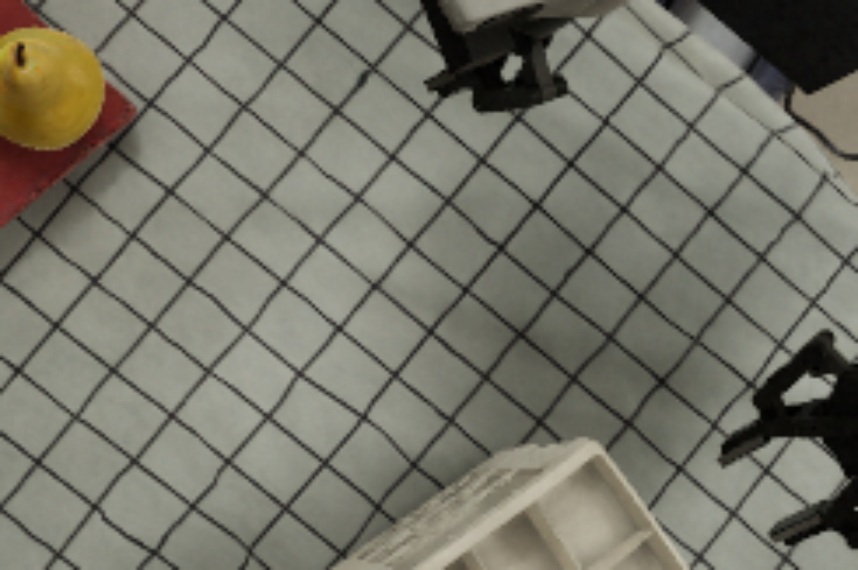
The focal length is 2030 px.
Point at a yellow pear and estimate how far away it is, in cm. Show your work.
Location: (22, 71)
Edge pixels: (43, 27), (43, 150)
Size in pixels = 150 - 27 = 123 px
Actual size: about 7.3 cm
Depth = focal length * actual size / size in pixels = 2030 * 7.3 / 123 = 120.5 cm
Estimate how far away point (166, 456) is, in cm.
131.9
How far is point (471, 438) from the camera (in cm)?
135.7
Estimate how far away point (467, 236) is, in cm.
136.5
